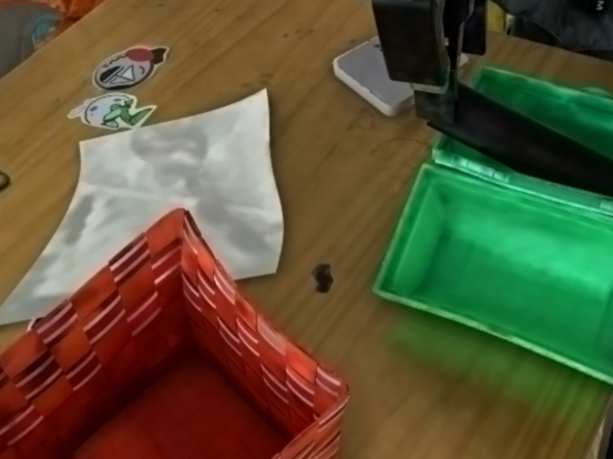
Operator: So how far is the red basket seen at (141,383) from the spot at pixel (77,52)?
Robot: 33.1 centimeters.
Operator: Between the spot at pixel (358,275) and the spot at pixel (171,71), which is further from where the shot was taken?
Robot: The spot at pixel (171,71).
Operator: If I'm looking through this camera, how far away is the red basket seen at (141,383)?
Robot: 44.6 centimeters.
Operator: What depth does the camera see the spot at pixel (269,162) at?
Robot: 54.8 centimeters.
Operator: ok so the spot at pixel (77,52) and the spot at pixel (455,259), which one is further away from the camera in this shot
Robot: The spot at pixel (77,52).
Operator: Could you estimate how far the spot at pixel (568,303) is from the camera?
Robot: 43.6 centimeters.
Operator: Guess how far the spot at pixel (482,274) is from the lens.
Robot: 45.6 centimeters.
